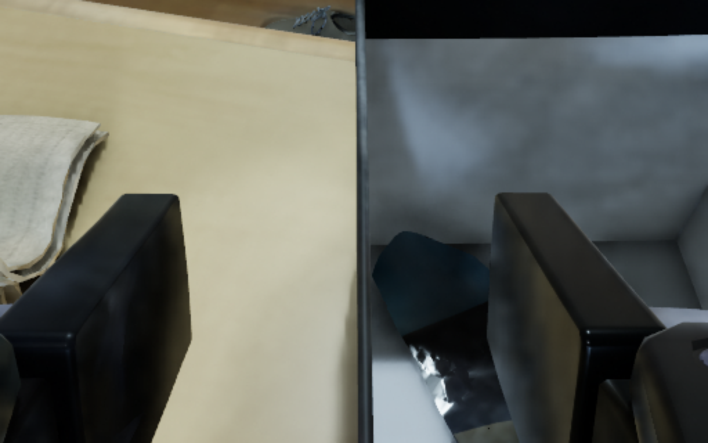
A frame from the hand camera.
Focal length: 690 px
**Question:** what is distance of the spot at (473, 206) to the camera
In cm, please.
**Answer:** Looks like 24cm.

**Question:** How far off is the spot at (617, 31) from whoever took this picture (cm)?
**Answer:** Somewhere near 18cm.

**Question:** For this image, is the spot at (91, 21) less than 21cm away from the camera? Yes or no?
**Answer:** no

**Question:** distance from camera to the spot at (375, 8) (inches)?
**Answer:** Looks like 7in.

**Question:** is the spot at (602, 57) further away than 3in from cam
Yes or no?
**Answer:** yes

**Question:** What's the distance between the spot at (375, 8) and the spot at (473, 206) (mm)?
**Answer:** Around 86mm, point to point.

